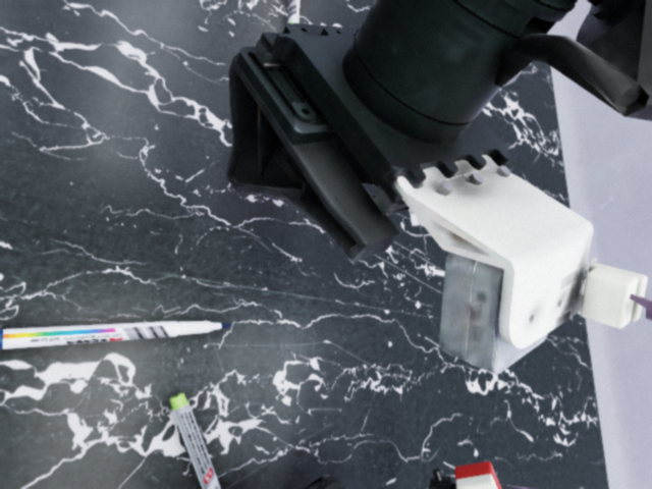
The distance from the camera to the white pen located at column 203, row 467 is 30.0 centimetres.
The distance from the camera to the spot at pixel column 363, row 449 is 37.4 centimetres.
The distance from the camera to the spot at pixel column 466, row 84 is 16.9 centimetres.
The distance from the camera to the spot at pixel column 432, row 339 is 43.8 centimetres.
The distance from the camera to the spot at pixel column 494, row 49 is 16.0 centimetres.
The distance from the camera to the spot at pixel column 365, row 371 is 39.2 centimetres.
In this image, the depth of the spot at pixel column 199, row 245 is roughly 34.4 centimetres.
